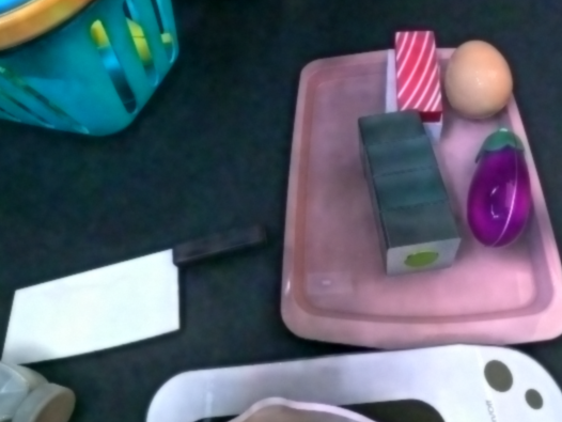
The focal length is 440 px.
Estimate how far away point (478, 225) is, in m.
0.236
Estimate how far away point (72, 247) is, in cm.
28.5
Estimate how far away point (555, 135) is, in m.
0.293
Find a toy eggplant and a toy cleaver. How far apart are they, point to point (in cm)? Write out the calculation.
Toy eggplant: at (504, 215), depth ≈ 22.9 cm
Toy cleaver: at (124, 303), depth ≈ 25.3 cm
Difference across the image ≈ 21.6 cm
Depth difference = 25.3 - 22.9 = 2.4 cm
Straight-line distance = √(difference across the image² + depth difference²) = √(21.6² + 2.4²) = 21.7 cm
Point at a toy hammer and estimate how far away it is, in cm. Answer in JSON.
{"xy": [26, 396], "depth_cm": 21.0}
